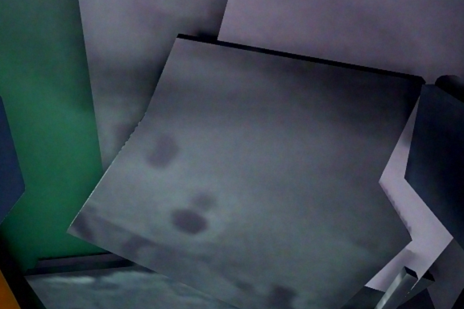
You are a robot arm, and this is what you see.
What is the Euclidean distance from the gripper fingertips to the grey polygonal slab at (303, 223) in inches? 1.6
How far from the tips of my gripper is the spot at (239, 286) in inches? 2.3
Give the along-axis distance from the fingertip plane to the spot at (271, 227). In inches, please. 0.5
Sideways distance, fingertips to the spot at (337, 51) in inches? Positive means right. +1.0
